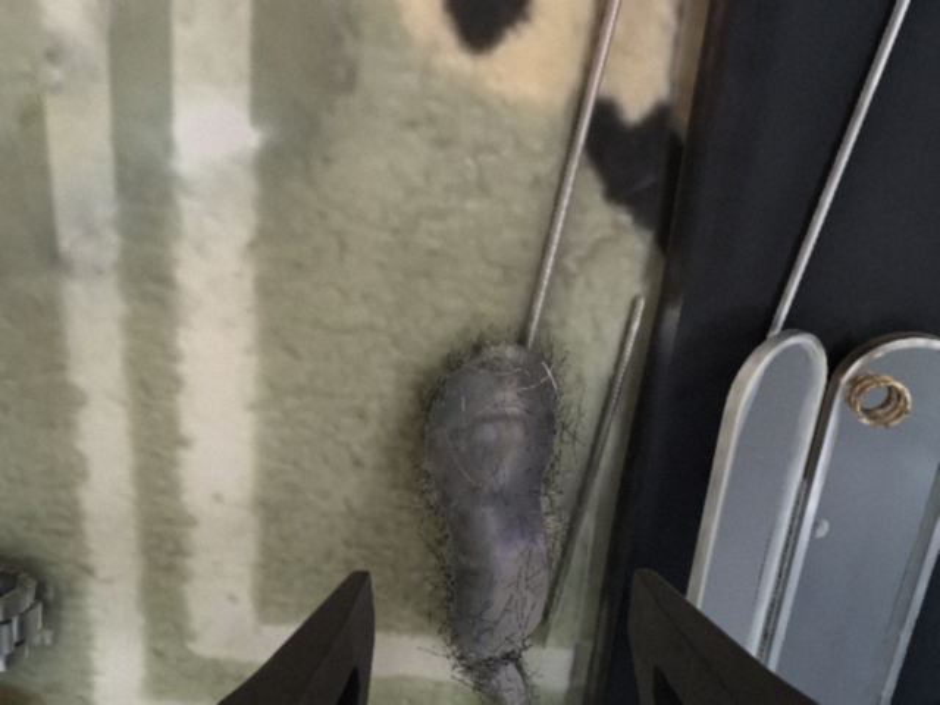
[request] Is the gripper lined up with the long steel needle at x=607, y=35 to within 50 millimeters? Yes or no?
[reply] no
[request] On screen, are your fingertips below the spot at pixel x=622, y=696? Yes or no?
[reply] No.
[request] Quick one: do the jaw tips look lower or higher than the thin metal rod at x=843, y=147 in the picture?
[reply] In the picture, the jaw tips appear lower than the thin metal rod at x=843, y=147.
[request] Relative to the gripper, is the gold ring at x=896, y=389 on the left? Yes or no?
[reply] no
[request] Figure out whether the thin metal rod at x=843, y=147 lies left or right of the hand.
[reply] Right.
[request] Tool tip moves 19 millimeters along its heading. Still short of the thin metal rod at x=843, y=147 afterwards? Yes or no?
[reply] yes
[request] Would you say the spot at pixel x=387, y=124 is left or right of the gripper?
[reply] Going by the photo, left.
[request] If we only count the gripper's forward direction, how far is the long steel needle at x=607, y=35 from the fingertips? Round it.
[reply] 0.05 meters or so.
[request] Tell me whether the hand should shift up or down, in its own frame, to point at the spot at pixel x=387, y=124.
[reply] Move the gripper up.
